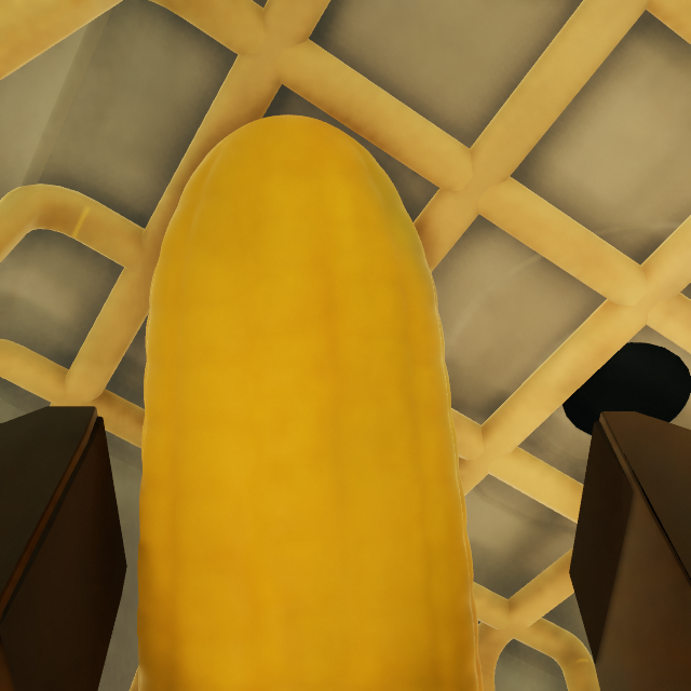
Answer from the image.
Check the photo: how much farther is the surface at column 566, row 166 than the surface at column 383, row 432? Approx. 2.5 centimetres
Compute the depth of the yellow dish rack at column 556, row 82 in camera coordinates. Approx. 7.6 centimetres
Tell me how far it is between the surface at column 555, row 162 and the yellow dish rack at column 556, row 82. Approx. 1.5 centimetres
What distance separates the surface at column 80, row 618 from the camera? Approx. 6.9 centimetres
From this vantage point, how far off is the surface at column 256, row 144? Approx. 7.2 centimetres
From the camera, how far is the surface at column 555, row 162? Approx. 8.9 centimetres
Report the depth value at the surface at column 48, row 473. Approx. 6.6 centimetres
